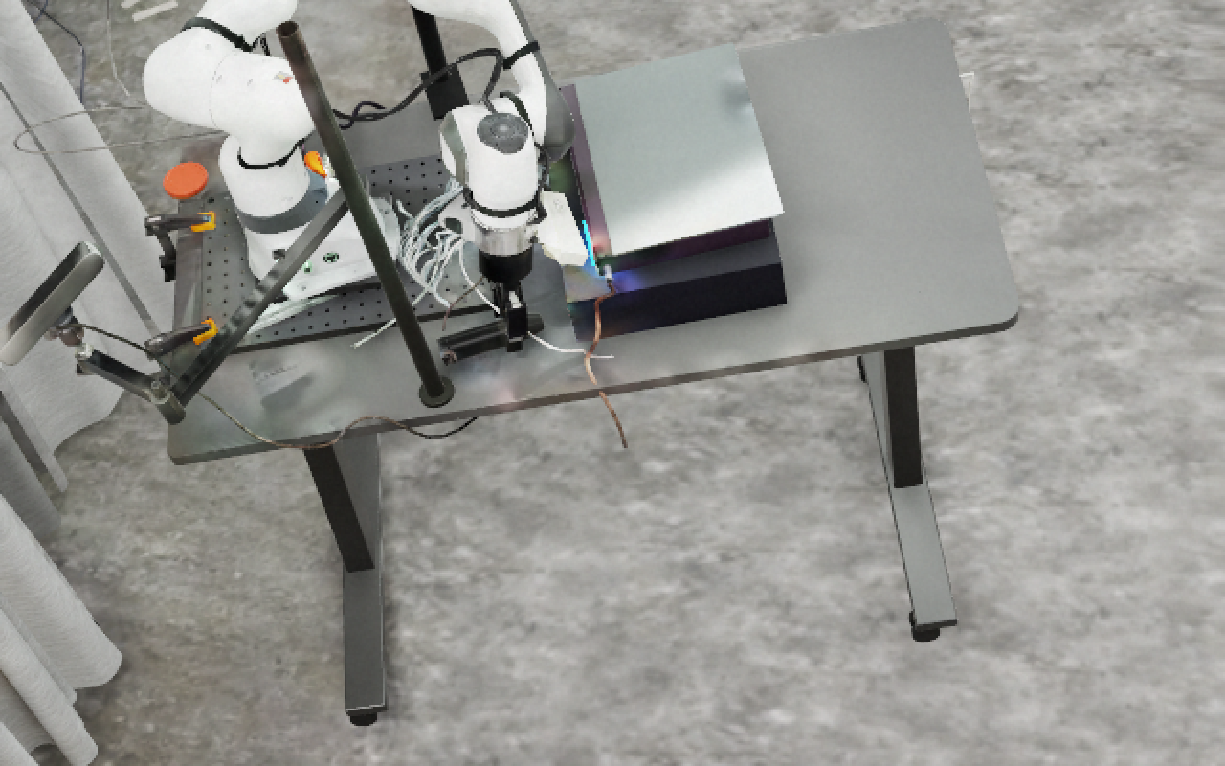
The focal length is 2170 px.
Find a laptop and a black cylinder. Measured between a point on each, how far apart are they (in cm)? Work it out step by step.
Laptop: pixel (699, 135), depth: about 305.6 cm
Black cylinder: pixel (469, 341), depth: about 302.8 cm
Difference across the image: about 43.5 cm
Depth difference = 305.6 - 302.8 = 2.8 cm
Total distance = sqrt(difference across the image^2 + depth difference^2) = sqrt(43.5^2 + 2.8^2) = 43.6 cm
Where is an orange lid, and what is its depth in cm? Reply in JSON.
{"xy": [184, 180], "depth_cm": 333.3}
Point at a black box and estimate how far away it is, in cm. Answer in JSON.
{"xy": [651, 293], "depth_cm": 297.7}
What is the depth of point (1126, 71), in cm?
438.2
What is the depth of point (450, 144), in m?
2.87
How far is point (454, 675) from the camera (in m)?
3.74
